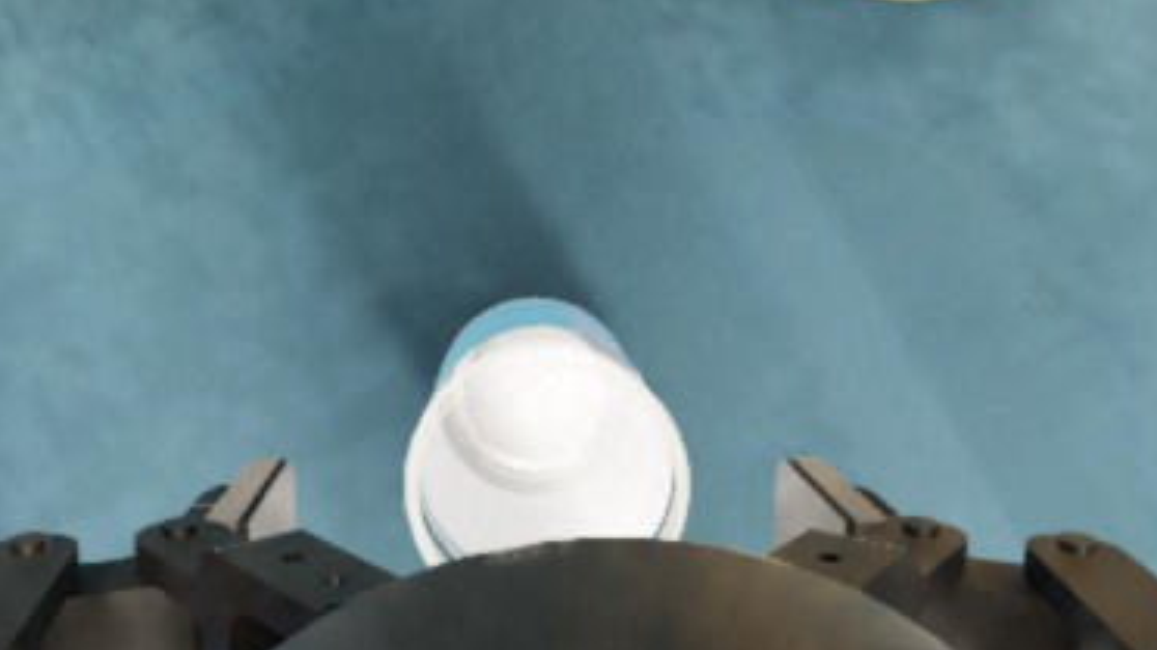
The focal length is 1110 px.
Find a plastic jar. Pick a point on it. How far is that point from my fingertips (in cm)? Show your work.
Where the fingertips would meet: pixel (534, 503), depth ≈ 20.2 cm
Plastic jar: pixel (555, 449), depth ≈ 22.8 cm
Forward = object depth - fingertip depth = 22.8 - 20.2 = 2.6 cm
Right of the fingertips ≈ 0.5 cm
Down from the fingertips ≈ -0.7 cm
Total distance = √(forward² + right² + down²) = √(2.6² + 0.5² + (-0.7)²) = 2.7 cm
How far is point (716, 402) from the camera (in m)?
0.317
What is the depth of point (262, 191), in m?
0.311
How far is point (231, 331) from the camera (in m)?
0.317
